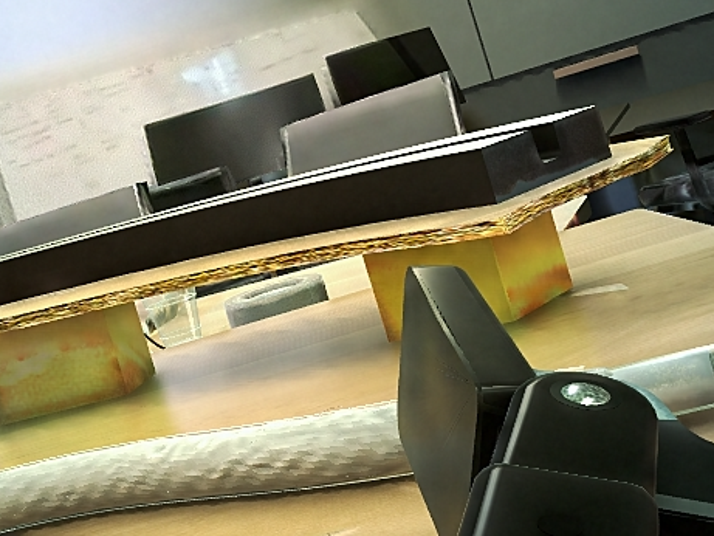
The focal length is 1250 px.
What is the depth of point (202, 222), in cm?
50.3
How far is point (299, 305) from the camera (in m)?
1.399
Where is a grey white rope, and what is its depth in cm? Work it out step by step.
Pixel: (293, 450)
Opposite edges: (174, 435), (184, 501)
Size in pixels = √((184 − 174)² + (501 − 435)²) = 67 px
True size ≈ 1.8 cm
Depth = focal length × true size ÷ size in pixels = 1250 × 1.8 ÷ 67 = 33.6 cm
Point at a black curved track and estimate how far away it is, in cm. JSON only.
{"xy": [468, 178], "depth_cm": 41.4}
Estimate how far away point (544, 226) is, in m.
0.463
